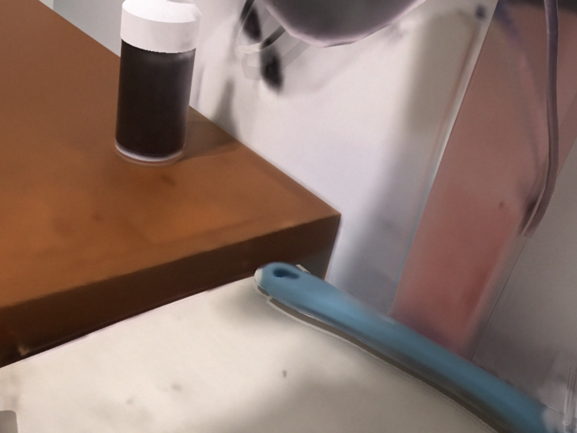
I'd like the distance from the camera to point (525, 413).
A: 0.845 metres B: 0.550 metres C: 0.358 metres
C
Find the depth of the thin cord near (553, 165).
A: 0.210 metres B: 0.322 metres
B
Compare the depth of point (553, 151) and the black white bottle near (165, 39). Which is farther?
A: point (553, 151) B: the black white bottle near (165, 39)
B
